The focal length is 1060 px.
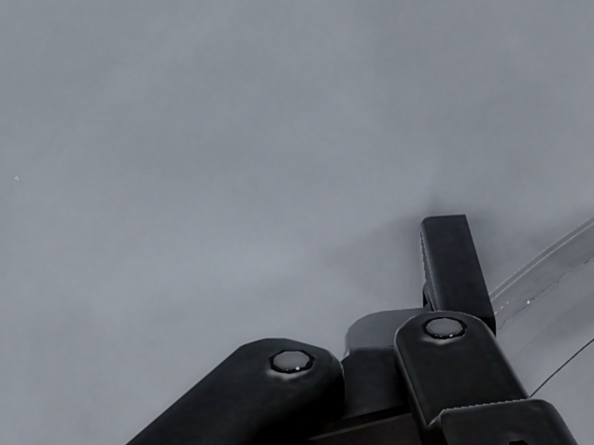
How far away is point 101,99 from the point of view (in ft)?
0.515

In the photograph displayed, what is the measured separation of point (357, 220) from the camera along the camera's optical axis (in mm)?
168

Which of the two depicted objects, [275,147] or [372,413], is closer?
[372,413]

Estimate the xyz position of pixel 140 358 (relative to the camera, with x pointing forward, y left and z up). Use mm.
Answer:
(173, 25, -22)

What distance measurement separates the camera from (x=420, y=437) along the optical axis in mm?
110

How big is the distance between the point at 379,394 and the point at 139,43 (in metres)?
0.065

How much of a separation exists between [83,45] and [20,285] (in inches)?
1.53

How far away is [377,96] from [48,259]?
56mm

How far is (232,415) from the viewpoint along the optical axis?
0.109m

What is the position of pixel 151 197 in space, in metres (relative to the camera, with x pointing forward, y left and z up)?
(0.163, 0.022, 0.004)

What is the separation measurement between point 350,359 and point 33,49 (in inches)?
2.56

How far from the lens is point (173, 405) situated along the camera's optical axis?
0.112 meters

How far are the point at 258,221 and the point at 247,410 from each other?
5.9 cm

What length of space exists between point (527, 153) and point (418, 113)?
0.019 metres

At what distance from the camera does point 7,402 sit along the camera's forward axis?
0.569 feet

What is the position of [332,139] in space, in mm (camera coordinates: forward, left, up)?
(162, -5, 13)

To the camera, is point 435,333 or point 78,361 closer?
point 435,333

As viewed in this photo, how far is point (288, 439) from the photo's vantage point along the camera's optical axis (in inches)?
4.41

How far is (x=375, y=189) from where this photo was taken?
16.6 centimetres

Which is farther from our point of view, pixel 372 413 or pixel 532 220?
pixel 532 220

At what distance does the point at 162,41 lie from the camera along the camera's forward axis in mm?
155
